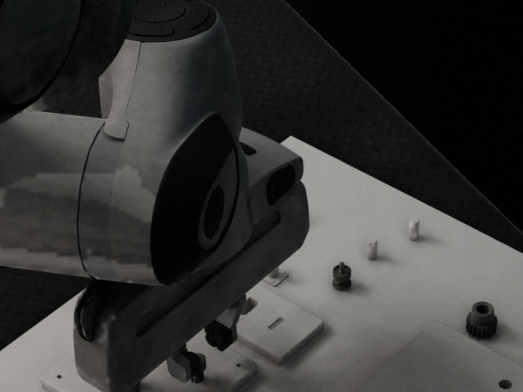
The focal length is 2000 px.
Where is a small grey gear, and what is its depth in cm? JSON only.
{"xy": [486, 326], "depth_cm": 144.0}
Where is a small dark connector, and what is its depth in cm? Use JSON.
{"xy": [339, 270], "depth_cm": 148.6}
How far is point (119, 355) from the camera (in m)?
1.291
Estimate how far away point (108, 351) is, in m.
1.283
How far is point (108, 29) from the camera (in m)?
0.965
